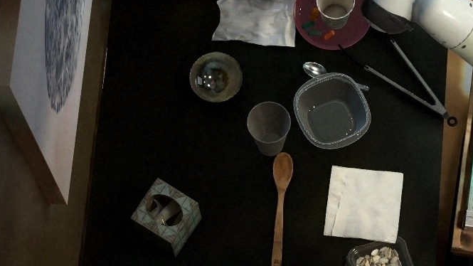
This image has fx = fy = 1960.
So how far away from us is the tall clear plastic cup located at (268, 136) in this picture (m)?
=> 4.53
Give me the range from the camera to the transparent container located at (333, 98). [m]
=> 4.55
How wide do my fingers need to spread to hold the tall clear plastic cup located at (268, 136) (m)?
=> 0.10
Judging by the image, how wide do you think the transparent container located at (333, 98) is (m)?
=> 0.16
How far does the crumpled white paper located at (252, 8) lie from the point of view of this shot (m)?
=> 4.63
